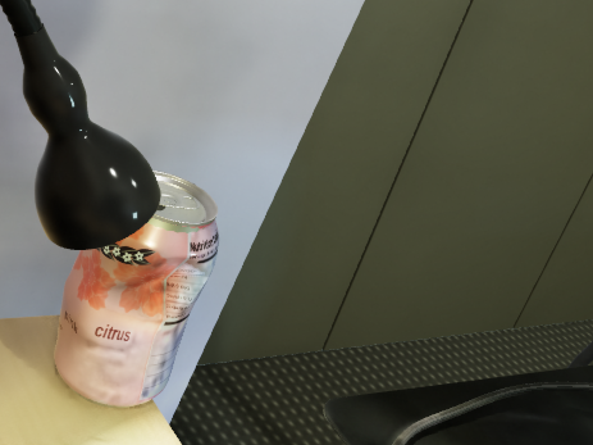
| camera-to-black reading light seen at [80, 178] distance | 9.9 in |
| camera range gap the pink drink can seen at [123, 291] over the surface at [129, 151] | 10.2 in |
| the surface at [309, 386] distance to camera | 78.8 in |
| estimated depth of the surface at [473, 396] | 29.3 in |
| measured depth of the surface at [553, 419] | 29.7 in |
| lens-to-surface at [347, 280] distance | 78.9 in |
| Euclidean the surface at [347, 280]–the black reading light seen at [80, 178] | 69.4 in |
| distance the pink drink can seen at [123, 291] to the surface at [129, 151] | 10.6 in |
